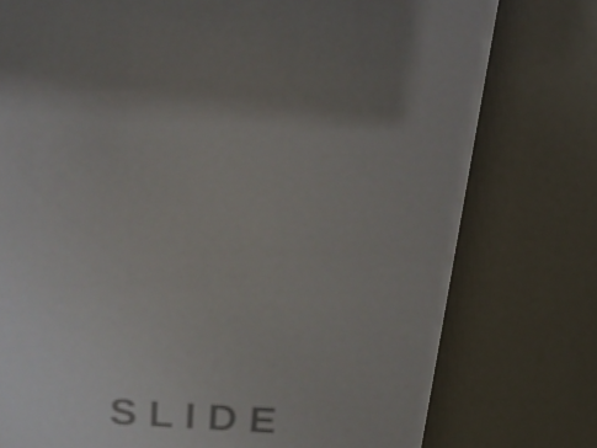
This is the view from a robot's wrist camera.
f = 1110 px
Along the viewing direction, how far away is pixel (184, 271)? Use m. 0.122
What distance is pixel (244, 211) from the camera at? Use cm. 11.8
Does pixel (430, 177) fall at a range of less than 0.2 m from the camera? Yes
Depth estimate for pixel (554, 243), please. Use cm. 14.4
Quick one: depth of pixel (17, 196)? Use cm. 11.6
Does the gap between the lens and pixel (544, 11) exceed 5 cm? Yes
